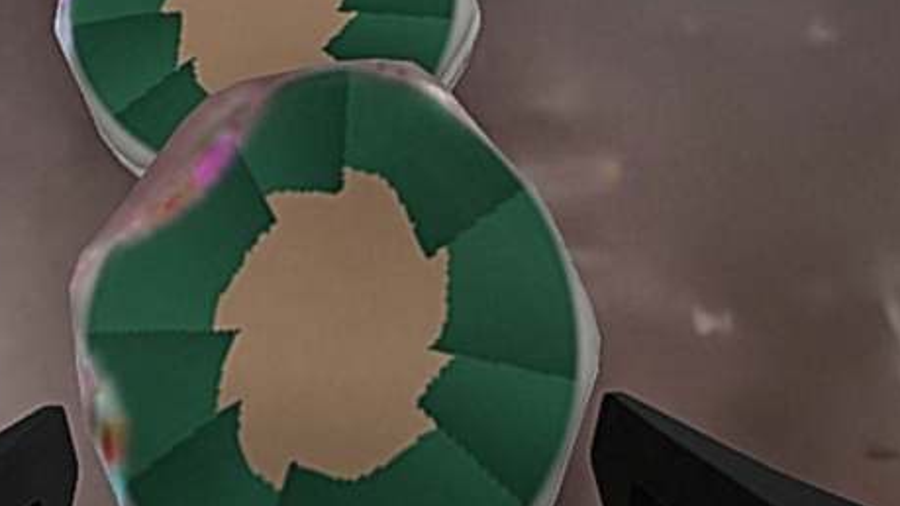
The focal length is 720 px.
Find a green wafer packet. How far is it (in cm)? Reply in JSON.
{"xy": [344, 412], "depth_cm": 11.2}
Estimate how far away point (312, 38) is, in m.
0.161
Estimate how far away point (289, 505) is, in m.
0.108
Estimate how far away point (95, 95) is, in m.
0.163
